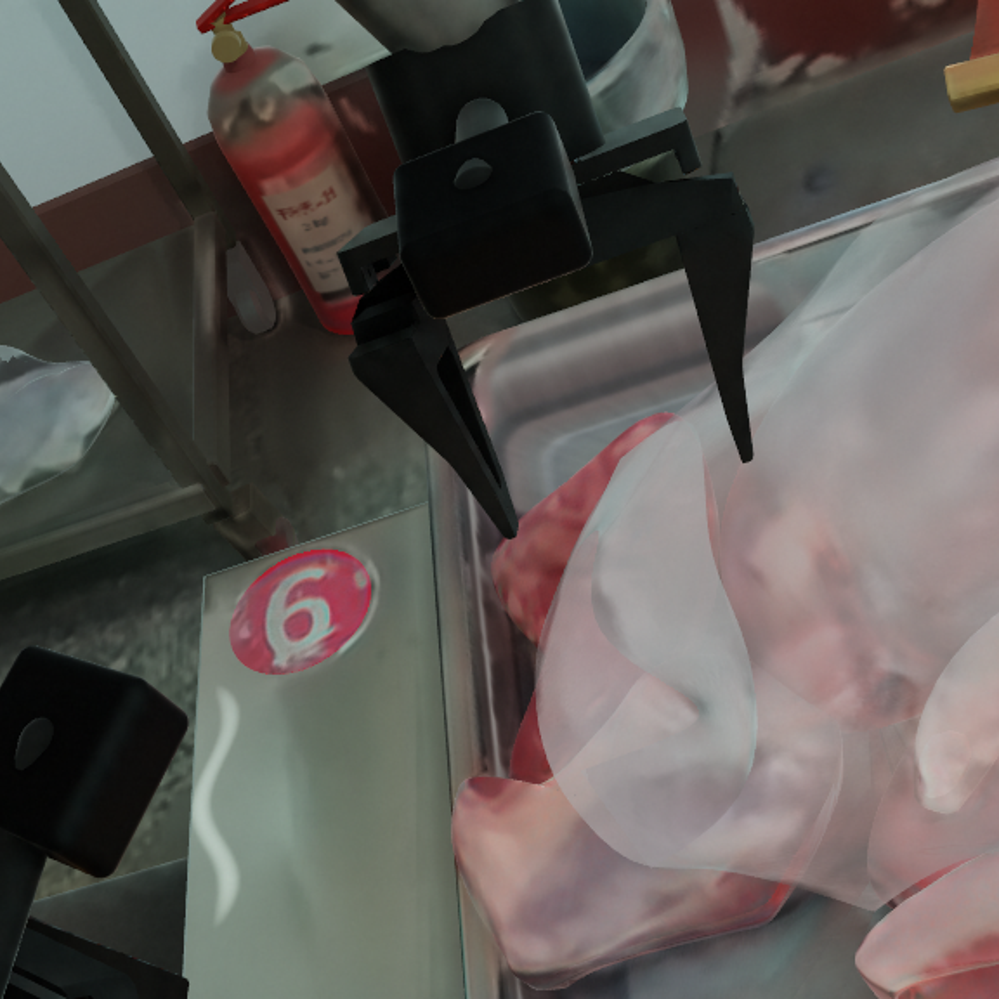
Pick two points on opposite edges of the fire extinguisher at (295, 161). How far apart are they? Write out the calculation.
Physical size ≈ 10.7 cm
Edge pixels: (242, 186), (348, 137)
Apparent size = √((348 - 242)² + (186 - 137)²) = 117 px
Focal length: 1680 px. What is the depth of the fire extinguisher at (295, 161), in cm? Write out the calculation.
Depth = focal length × physical size / apparent size = 1680 × 10.7 / 117 = 153.6 cm
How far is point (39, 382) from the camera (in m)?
1.507
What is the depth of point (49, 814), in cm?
35.9
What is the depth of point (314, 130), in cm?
150.8
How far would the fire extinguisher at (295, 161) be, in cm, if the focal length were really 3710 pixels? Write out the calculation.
Depth = focal length × physical size / apparent size = 3710 × 10.7 / 117 = 339.3 cm
